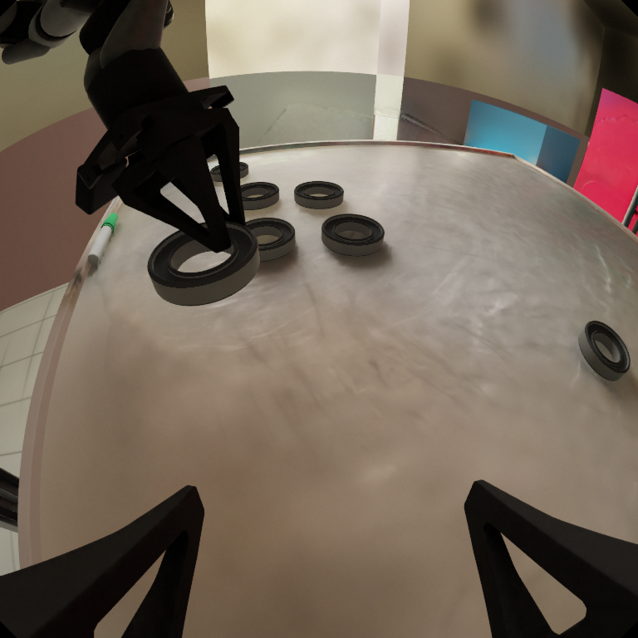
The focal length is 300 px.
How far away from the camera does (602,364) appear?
0.675ft

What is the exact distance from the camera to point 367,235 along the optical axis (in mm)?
357

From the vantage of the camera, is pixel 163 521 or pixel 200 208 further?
pixel 200 208

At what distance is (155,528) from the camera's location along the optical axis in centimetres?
5.3

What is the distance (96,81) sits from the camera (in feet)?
0.331

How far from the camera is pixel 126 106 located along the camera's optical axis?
11.5 cm

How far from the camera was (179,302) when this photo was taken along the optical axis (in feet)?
0.537

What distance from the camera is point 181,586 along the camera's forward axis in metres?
0.056

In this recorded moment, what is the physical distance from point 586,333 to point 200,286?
35.5 centimetres

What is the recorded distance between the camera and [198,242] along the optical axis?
0.197m

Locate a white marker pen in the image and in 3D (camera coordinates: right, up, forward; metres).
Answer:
[96,246], at (-0.299, 0.098, 0.323)

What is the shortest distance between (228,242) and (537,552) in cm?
21.0

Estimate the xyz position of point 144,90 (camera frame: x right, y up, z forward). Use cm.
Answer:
(-9.7, 12.7, 11.4)

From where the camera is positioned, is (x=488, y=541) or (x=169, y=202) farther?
(x=169, y=202)

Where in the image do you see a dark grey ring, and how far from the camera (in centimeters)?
[350,220], 35.8 centimeters

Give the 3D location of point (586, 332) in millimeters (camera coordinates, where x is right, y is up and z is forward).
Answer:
(282, -14, 232)

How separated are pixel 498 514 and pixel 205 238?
206 mm

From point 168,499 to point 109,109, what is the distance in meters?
0.194

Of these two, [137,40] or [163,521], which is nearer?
[163,521]
